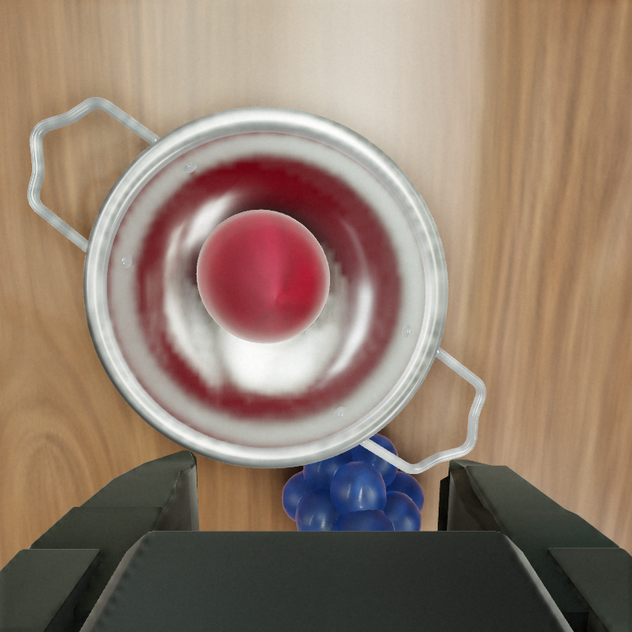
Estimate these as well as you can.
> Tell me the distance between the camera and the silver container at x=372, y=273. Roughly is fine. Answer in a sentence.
I'd say 0.15 m.
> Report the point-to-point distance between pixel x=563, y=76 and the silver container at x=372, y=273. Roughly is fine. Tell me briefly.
Around 0.09 m, point to point.
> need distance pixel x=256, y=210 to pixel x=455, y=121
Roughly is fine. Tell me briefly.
Around 0.07 m.
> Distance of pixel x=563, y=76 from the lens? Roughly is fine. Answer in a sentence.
It's roughly 0.14 m from the lens.
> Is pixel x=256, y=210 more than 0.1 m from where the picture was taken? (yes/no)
yes
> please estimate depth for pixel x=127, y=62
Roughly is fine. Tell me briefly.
Estimated at 0.14 m.
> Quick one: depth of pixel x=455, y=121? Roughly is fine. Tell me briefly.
Looks like 0.14 m.
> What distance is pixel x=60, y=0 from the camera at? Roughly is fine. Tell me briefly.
Looks like 0.14 m.
